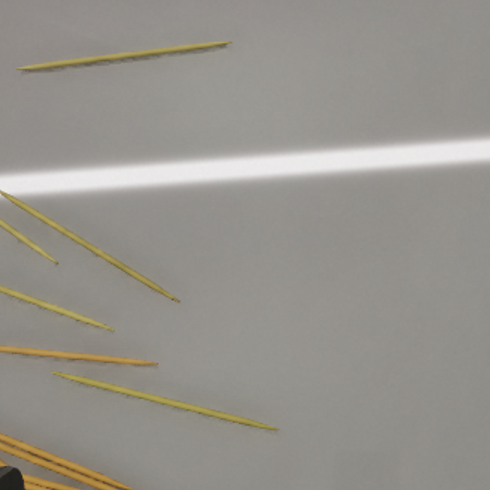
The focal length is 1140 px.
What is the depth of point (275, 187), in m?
0.31
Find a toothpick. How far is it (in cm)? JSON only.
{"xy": [199, 408], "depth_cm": 29.1}
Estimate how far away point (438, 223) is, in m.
0.31
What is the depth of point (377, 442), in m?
0.29
